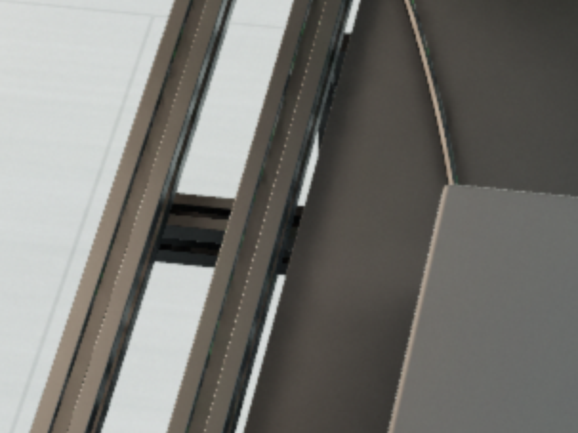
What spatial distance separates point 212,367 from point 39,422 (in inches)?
4.05

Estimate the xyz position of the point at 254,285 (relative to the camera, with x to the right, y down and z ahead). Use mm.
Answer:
(-19, 38, 1994)

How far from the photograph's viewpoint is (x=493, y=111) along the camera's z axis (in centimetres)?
214.4

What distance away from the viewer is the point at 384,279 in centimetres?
203.1

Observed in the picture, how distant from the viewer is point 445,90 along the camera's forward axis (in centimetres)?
216.0

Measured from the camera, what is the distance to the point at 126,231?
2038 millimetres

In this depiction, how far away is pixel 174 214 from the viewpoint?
2.087m

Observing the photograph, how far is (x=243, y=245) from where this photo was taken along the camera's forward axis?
2027 millimetres

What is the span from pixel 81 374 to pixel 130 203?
145 mm

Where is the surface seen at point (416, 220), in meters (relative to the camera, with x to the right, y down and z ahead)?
(0.074, 0.002, 2.070)

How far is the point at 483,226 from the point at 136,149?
0.237 m

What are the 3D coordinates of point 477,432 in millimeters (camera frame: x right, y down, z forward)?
(97, 111, 1836)

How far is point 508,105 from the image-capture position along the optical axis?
2.148 m

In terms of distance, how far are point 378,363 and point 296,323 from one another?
0.185 ft

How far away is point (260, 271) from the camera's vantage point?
200.2 cm

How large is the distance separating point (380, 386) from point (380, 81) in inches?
10.58

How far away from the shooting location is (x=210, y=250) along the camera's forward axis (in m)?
2.091

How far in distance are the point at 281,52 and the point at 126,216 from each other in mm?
168
